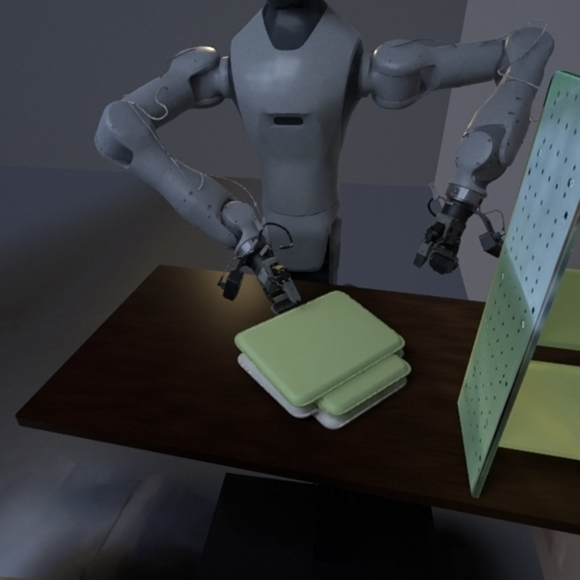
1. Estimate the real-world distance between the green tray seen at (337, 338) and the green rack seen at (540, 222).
around 459 mm
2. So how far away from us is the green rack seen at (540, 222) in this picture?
around 536 mm
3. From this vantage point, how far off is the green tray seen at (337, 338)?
around 905 mm
